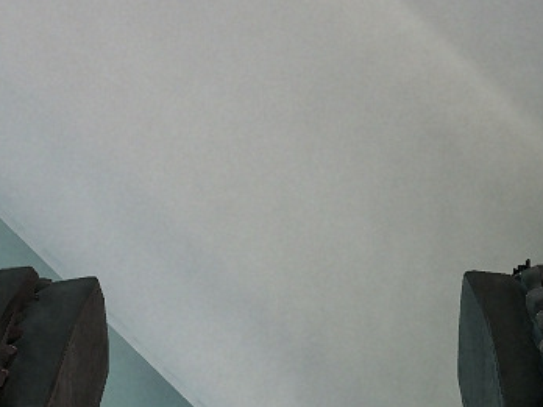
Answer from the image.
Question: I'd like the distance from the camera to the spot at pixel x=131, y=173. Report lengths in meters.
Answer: 0.369 metres.

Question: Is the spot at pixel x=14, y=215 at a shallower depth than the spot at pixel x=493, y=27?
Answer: No.

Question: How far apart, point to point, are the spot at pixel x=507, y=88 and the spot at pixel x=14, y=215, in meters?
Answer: 0.176 metres.

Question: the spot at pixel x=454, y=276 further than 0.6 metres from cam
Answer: No.

